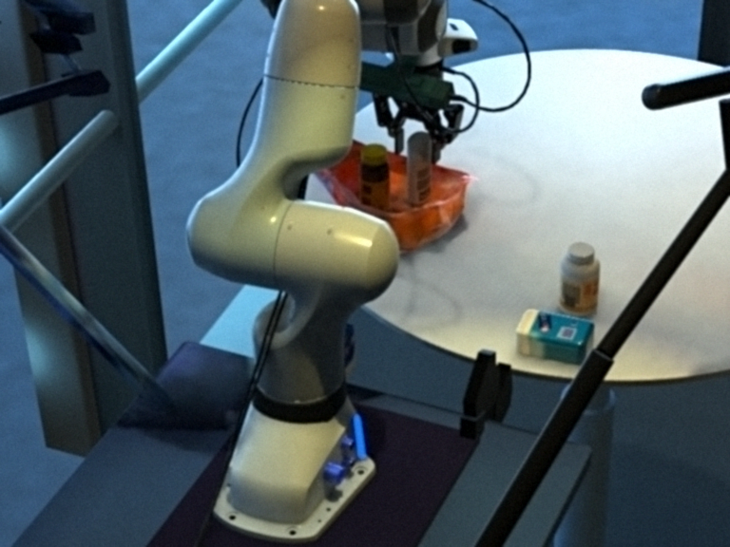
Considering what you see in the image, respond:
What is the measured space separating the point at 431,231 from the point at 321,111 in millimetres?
685

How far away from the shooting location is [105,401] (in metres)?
3.75

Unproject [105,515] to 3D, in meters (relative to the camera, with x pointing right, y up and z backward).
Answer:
(-0.324, -0.301, -2.280)

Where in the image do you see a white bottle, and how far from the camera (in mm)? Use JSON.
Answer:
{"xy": [578, 287], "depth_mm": 2537}

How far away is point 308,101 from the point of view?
6.733 feet

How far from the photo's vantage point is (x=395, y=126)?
2741 mm

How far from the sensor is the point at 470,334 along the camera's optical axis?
2.54 metres

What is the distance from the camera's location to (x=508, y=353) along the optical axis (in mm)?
2509

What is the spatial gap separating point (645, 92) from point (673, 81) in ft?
0.11

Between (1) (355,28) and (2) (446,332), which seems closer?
(1) (355,28)

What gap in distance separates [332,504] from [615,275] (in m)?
0.63

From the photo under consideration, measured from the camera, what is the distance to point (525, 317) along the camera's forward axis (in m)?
2.51

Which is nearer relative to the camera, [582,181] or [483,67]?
[582,181]

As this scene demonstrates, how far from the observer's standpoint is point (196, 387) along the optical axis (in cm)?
247.9

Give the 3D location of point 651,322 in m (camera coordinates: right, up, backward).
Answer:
(0.400, -0.068, -2.557)

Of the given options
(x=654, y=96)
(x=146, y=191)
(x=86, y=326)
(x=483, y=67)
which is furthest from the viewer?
(x=146, y=191)

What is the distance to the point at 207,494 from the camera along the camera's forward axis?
2288 millimetres

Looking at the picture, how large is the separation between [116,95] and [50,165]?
0.20 meters
